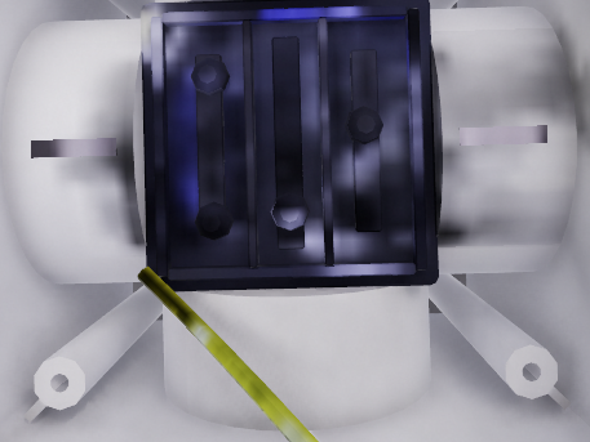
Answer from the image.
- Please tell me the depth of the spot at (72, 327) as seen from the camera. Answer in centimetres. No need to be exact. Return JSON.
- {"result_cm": 10}
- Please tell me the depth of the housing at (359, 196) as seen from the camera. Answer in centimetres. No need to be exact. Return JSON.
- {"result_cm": 8}
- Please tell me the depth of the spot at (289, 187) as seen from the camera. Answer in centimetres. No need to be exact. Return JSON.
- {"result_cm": 8}
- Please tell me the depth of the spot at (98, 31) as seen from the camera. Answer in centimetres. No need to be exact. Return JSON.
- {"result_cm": 8}
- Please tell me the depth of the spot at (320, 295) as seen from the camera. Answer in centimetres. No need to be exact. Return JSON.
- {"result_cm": 8}
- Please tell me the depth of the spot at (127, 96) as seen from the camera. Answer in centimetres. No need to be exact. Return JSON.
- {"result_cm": 8}
